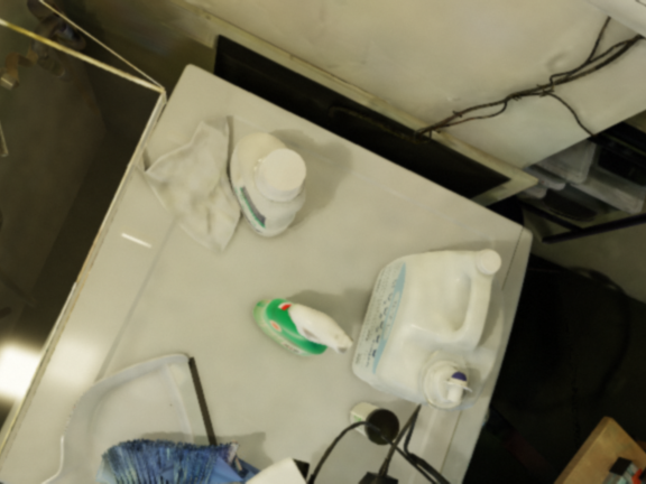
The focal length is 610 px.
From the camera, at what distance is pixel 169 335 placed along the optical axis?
3.138 ft

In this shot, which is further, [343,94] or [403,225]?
[343,94]

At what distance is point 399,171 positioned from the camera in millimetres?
1070

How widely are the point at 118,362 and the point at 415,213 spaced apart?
0.537 meters

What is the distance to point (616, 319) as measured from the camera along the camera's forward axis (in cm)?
228.5

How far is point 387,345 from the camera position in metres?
0.861

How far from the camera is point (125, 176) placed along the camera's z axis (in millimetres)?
705

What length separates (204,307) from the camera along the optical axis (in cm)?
97.3

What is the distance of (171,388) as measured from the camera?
94.0 centimetres

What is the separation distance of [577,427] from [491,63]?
68.69 inches

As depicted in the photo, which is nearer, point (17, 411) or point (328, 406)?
point (17, 411)

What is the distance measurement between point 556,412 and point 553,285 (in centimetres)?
46.4

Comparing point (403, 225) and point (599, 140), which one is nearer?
point (403, 225)

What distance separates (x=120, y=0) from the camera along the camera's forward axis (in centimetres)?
112.9

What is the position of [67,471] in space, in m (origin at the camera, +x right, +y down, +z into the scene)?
(-0.346, 0.312, 0.858)

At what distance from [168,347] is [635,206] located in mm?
1478

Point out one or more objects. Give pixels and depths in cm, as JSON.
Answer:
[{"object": "small white laundry bottle", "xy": [274, 215], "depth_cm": 86.2}, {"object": "white laundry detergent jug", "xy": [398, 348], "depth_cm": 83.9}, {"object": "crumpled white sheet", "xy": [199, 195], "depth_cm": 98.7}]

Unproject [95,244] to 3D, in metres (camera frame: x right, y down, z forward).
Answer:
(-0.249, 0.003, 0.690)
